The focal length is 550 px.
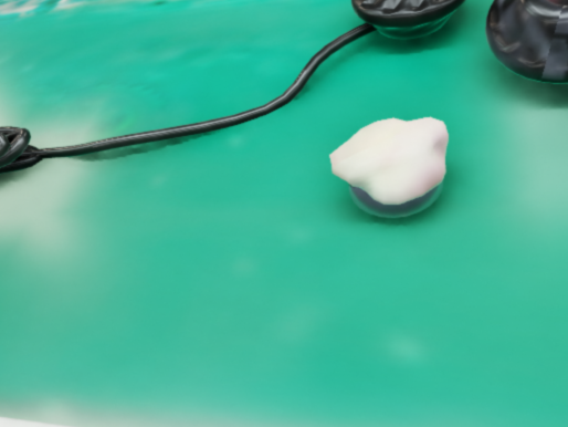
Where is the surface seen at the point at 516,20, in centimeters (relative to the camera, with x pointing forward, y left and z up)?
(15.1, -6.3, 5.2)

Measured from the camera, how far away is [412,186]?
13.3 cm

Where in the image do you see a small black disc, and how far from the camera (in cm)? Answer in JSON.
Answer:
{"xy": [400, 1], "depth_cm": 18.2}

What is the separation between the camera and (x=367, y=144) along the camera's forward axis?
138 mm

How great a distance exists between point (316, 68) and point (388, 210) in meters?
0.070

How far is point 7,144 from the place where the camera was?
0.609 ft

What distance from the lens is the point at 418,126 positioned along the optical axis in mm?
138

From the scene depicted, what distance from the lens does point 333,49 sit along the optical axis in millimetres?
191

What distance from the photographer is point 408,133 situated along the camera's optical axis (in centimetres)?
13.7

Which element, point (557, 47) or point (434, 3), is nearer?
point (557, 47)

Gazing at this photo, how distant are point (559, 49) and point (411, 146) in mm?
51

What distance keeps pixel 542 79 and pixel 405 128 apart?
45 millimetres

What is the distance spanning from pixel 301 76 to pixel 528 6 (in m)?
0.071

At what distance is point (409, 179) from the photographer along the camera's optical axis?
13.3 cm

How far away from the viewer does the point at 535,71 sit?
0.151 meters

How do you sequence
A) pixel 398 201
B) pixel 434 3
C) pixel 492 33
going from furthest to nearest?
1. pixel 434 3
2. pixel 492 33
3. pixel 398 201

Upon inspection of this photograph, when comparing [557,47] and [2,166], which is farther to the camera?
[2,166]

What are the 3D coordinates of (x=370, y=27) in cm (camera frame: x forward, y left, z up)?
(19.5, -3.0, 6.6)
